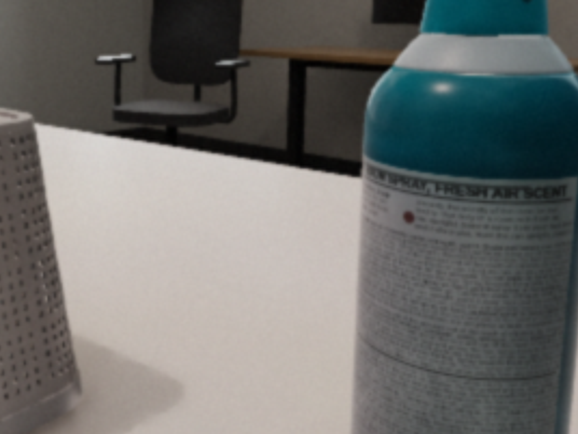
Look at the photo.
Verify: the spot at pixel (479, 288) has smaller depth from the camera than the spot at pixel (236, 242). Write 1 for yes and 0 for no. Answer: 1
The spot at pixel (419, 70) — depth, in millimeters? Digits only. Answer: 222
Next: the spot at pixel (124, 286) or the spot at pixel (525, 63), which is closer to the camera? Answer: spot at pixel (525, 63)
